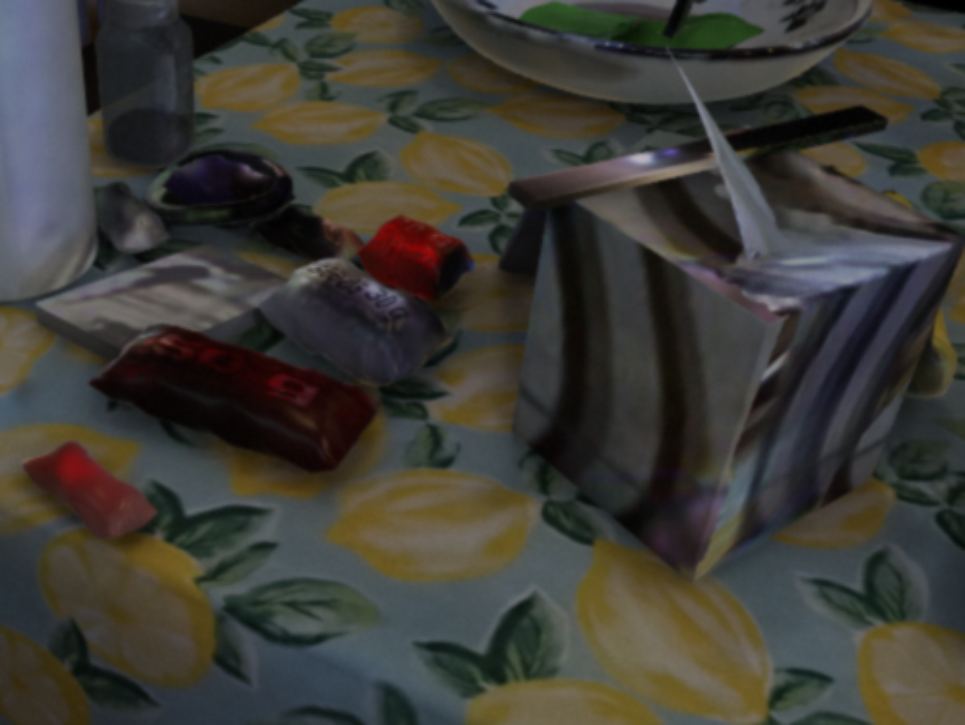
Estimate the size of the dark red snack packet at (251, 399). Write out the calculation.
Real size ≈ 11.7 cm
Endpoints: (120, 356), (360, 436)
Size in pixels = √((360 - 120)² + (436 - 356)²) = 253 px
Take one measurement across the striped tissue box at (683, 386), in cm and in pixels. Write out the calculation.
Real size ≈ 17.3 cm
Endpoints: (608, 514), (817, 161)
Size in pixels = √((817 - 608)² + (514 - 161)²) = 410 px
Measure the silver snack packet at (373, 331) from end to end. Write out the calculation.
Real size ≈ 8.0 cm
Endpoints: (286, 282), (427, 362)
Size in pixels = √((427 - 286)² + (362 - 282)²) = 162 px
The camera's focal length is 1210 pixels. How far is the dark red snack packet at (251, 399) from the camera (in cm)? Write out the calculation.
Depth = focal length · real size / size in pixels = 1210 · 11.7 / 253 = 56.0 cm
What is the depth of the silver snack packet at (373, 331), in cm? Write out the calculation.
Depth = focal length · real size / size in pixels = 1210 · 8.0 / 162 = 59.8 cm
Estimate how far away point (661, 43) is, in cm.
88.7
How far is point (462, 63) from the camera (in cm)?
91.2
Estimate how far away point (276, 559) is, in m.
0.490
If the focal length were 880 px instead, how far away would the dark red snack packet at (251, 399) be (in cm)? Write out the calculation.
Depth = focal length · real size / size in pixels = 880 · 11.7 / 253 = 40.7 cm
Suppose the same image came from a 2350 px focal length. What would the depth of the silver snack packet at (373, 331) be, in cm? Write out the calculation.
Depth = focal length · real size / size in pixels = 2350 · 8.0 / 162 = 116.0 cm
